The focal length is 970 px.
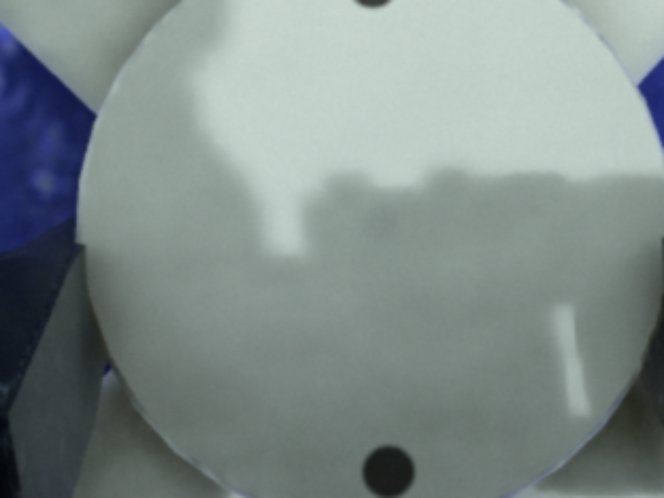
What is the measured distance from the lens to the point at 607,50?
109 mm

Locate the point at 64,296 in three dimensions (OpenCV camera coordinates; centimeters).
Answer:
(-2.6, 0.5, 9.5)

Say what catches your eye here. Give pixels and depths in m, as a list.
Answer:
- white fitting (343,237): 0.106 m

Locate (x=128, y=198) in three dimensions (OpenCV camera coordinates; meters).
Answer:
(-0.022, -0.005, 0.105)

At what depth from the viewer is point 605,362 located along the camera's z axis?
0.107 metres

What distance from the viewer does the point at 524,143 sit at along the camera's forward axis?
0.353 feet

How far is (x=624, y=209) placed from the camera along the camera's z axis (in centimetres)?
10.8

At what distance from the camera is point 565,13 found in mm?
109

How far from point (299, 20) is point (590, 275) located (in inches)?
1.68

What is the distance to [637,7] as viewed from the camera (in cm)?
12.0

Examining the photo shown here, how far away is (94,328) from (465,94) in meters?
0.048

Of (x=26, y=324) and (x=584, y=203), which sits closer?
(x=26, y=324)

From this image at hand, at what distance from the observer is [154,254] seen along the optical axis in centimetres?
10.5

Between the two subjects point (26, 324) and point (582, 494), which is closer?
point (26, 324)

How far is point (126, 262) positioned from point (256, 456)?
0.082 ft

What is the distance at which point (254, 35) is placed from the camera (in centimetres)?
10.7

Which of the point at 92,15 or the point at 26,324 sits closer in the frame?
the point at 26,324

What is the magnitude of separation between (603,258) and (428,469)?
0.099 feet
